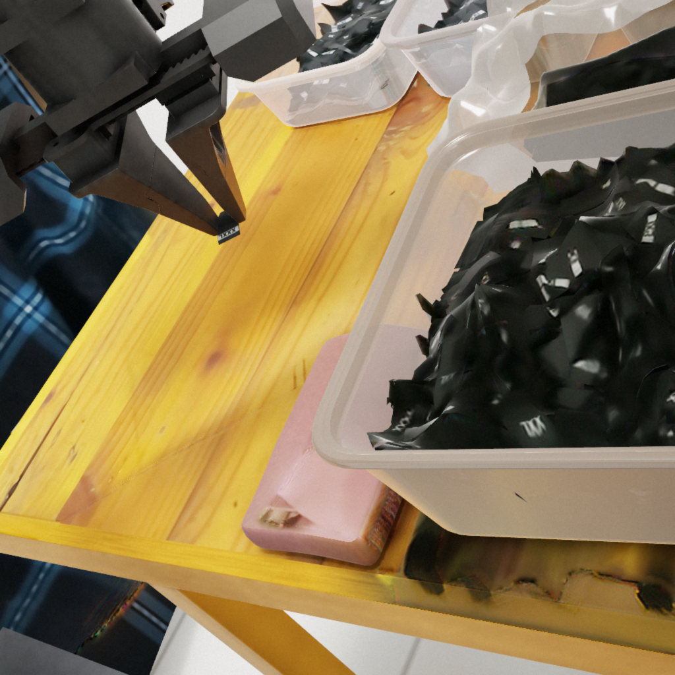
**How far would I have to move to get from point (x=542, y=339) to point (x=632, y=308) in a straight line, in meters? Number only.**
0.036

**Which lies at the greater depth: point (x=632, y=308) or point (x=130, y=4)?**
point (x=130, y=4)

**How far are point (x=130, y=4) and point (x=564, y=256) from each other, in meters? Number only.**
0.212

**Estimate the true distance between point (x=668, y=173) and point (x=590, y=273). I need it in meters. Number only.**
0.053

